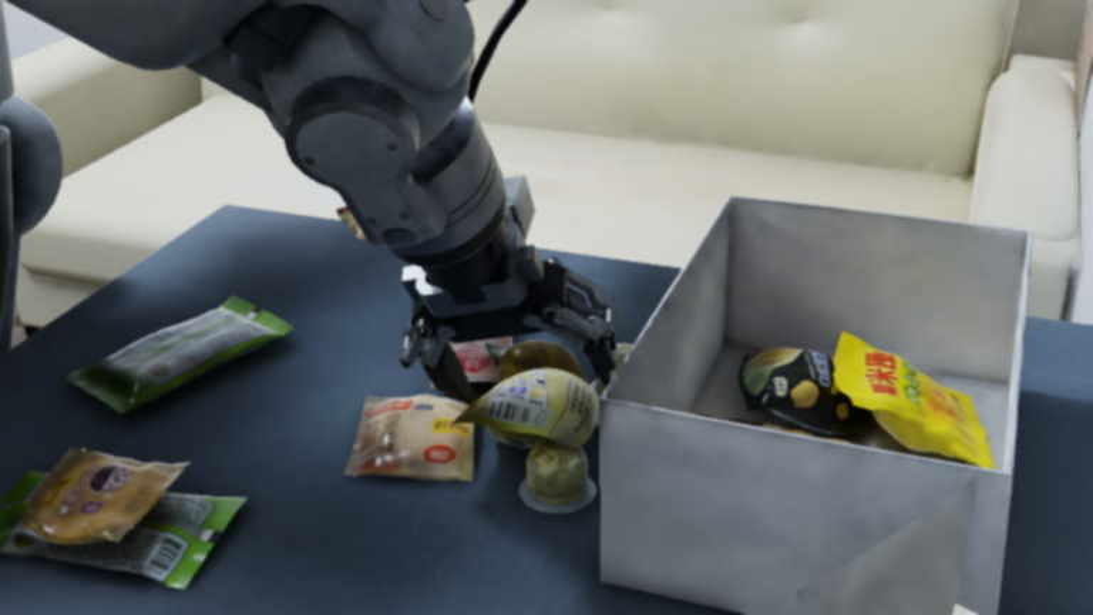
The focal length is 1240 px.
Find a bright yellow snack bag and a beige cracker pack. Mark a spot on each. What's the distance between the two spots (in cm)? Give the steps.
Bright yellow snack bag: pixel (857, 372), depth ≈ 82.1 cm
Beige cracker pack: pixel (439, 454), depth ≈ 80.2 cm
Difference across the image ≈ 28.0 cm
Depth difference = 82.1 − 80.2 = 1.9 cm
Straight-line distance = √(difference across the image² + depth difference²) = √(28.0² + 1.9²) = 28.1 cm
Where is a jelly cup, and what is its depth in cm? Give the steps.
Pixel: (568, 489)
Opposite edges: (551, 513), (569, 445)
Apparent span = √((569 − 551)² + (513 − 445)²) = 70 px
True span ≈ 4.3 cm
Depth = focal length × true span / apparent span = 1240 × 4.3 / 70 = 76.2 cm
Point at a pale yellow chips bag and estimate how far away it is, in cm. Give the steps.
Pixel: (511, 416)
Opposite edges: (525, 371), (525, 448)
Apparent span = 448 − 371 = 77 px
True span ≈ 5.0 cm
Depth = focal length × true span / apparent span = 1240 × 5.0 / 77 = 80.5 cm
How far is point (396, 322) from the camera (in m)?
0.986
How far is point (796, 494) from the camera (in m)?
0.633
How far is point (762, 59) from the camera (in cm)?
194.5
